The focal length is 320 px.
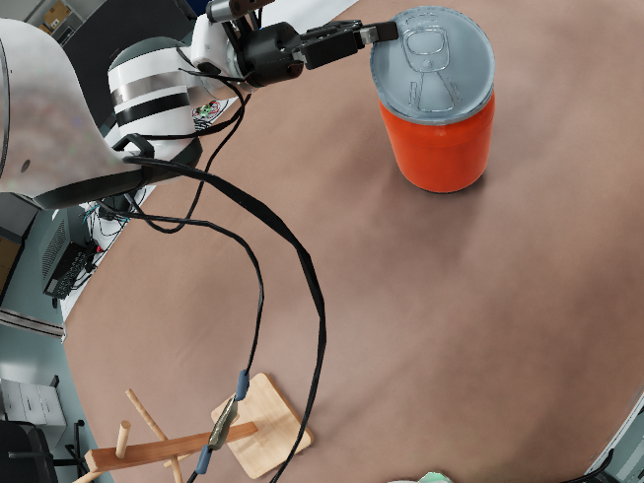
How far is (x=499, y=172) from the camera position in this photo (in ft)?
1.651

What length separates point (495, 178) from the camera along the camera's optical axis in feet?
1.650

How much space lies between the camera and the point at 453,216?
512mm

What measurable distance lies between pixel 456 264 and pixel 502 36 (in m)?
0.632

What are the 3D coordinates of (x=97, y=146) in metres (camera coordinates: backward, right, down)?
(-0.184, -0.166, -0.067)

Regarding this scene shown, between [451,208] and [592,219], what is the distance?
0.270m

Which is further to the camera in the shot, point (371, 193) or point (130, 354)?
point (130, 354)

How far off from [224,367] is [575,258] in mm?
672

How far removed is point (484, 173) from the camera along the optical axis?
0.514 m

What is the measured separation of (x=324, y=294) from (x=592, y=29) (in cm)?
102.3

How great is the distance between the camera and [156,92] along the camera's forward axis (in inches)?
11.36

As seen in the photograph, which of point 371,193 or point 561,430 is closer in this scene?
point 561,430

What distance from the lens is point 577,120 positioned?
46.6 centimetres

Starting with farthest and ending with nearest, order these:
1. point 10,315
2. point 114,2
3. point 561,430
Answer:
point 114,2 > point 10,315 > point 561,430

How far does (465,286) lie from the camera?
1.531 ft

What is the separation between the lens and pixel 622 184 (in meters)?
0.394

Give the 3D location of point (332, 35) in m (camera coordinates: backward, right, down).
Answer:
(-0.268, 0.009, -0.204)

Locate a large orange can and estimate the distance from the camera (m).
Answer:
[458,106], 0.334 m
